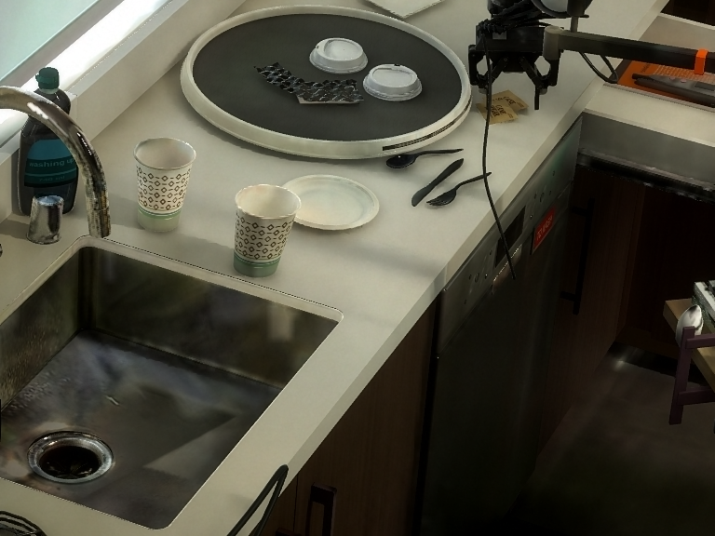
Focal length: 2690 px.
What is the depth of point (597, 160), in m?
4.396
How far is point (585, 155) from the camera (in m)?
4.392
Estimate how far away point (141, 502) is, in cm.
358.2
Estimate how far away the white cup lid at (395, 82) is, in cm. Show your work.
Physical size ≈ 9.0 cm
Edges: (363, 82), (420, 82)
Size in the image = 420 − 363 = 57 px
Distance = focal length × physical size / size in the image = 2690 × 9.0 / 57 = 424.7 cm
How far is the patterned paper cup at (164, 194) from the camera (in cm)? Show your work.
Physical size ≈ 13.4 cm
Edges: (164, 137), (164, 231)
Size in the image = 231 − 137 = 94 px
Distance = focal length × physical size / size in the image = 2690 × 13.4 / 94 = 383.5 cm
